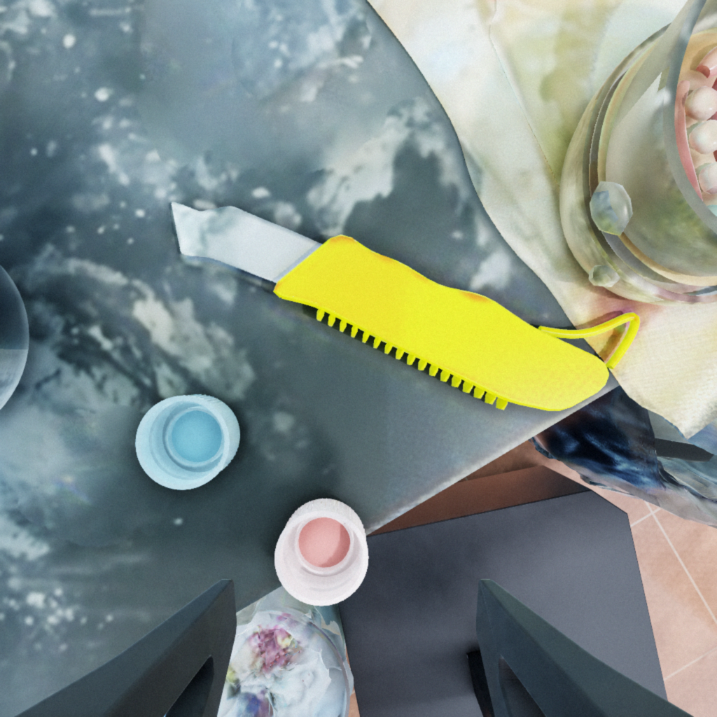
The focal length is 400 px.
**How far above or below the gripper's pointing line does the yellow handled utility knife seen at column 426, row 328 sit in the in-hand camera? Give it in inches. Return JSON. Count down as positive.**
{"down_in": -2.3}

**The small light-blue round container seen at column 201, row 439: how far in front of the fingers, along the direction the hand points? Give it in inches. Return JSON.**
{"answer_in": 2.3}

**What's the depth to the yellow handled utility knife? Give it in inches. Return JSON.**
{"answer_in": 5.6}

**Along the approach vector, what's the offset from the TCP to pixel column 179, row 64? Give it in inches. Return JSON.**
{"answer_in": 3.7}

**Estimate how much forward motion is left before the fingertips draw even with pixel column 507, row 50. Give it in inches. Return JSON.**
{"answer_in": 3.7}

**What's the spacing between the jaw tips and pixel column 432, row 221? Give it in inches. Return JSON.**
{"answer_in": 5.1}

